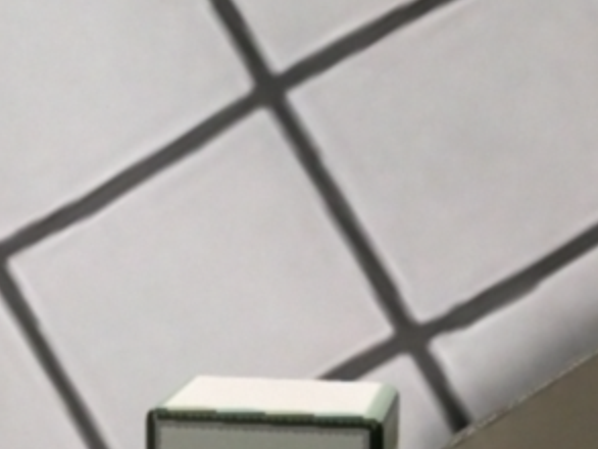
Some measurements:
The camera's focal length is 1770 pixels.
Which one is more in the foreground, point (170, 313) or point (307, 409)?
A. point (170, 313)
B. point (307, 409)
Answer:
B
what's the real distance point (568, 233) to point (307, 409)
A. 0.213 meters
B. 0.047 meters
C. 0.100 meters
Answer:
C
What's the depth to point (488, 403)?
A. 0.242 meters
B. 0.156 meters
Answer:
A
Depth estimate for point (223, 21), please.
A. 0.153 meters
B. 0.243 meters
Answer:
B
Find the distance between point (568, 233) and the camera.
A. 0.818 meters
B. 0.442 meters
C. 0.129 meters
D. 0.238 meters
Answer:
D
How far from point (329, 258) is point (223, 21)?
A. 0.057 meters
B. 0.036 meters
Answer:
B
Based on this photo, what's the distance between point (170, 313) and point (535, 58)?
A. 0.089 meters
B. 0.043 meters
C. 0.129 meters
D. 0.062 meters
Answer:
D
depth of point (535, 58)
A. 0.735 meters
B. 0.134 meters
C. 0.417 meters
D. 0.237 meters
Answer:
D
